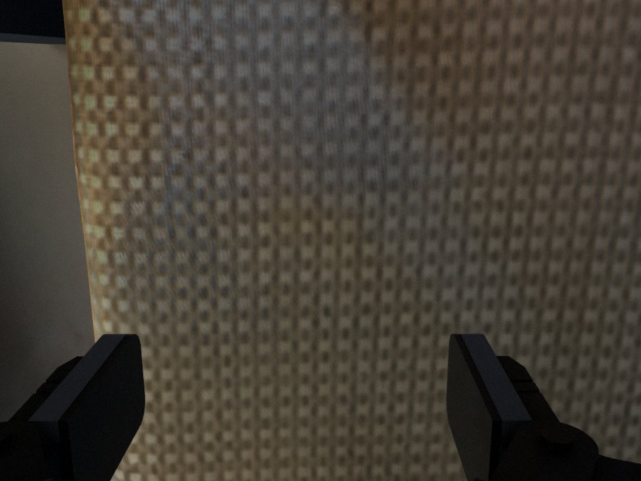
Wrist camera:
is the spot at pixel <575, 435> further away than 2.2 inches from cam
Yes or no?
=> Yes
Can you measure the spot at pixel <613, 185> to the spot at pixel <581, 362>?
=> I'd say 5.2 inches.
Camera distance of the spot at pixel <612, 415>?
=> I'd say 17.8 inches.
